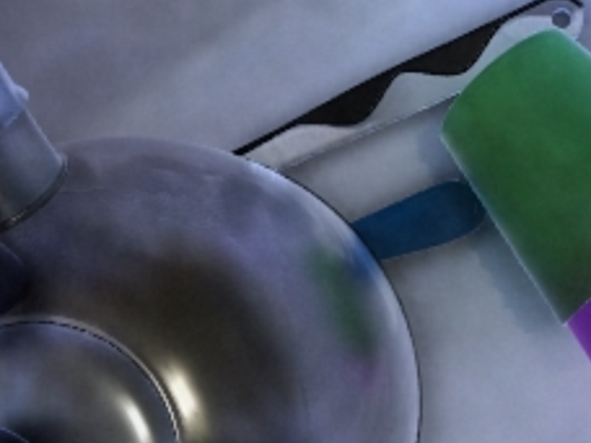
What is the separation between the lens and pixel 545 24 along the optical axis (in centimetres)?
37.9

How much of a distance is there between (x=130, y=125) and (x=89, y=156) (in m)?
0.103

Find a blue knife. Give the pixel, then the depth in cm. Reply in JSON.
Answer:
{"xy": [426, 216], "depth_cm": 37.8}

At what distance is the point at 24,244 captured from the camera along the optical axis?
0.894ft

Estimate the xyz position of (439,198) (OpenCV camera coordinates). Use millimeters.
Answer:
(55, -9, 377)

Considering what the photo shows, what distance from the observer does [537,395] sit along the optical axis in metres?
0.374

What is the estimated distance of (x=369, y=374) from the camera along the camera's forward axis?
0.949 ft

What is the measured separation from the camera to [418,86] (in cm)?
38.4

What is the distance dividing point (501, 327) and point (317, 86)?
11.9 centimetres

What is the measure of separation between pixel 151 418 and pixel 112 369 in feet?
0.052

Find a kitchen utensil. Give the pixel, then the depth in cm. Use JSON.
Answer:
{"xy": [351, 115], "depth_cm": 38.6}

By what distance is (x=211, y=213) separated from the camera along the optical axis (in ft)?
0.929

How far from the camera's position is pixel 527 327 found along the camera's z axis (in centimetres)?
37.7

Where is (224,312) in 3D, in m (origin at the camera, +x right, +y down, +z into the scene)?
(-0.019, 0.024, 0.266)

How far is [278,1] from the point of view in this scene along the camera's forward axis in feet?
1.257
